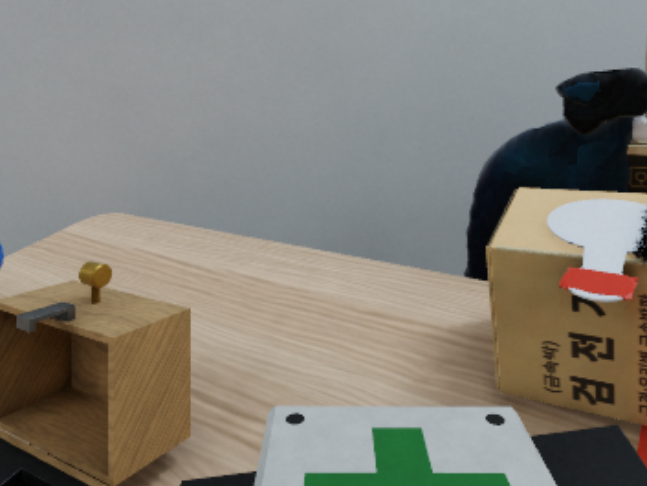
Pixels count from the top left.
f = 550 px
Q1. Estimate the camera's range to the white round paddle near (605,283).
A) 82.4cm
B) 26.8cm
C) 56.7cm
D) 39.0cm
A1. B

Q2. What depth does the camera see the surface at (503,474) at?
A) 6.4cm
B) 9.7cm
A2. B

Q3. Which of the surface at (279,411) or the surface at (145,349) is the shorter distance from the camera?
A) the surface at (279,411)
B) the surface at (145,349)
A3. A

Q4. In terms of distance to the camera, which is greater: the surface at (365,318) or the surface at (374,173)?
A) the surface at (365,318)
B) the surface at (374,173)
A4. B

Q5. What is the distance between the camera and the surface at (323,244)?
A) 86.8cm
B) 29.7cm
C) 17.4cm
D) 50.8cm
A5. A

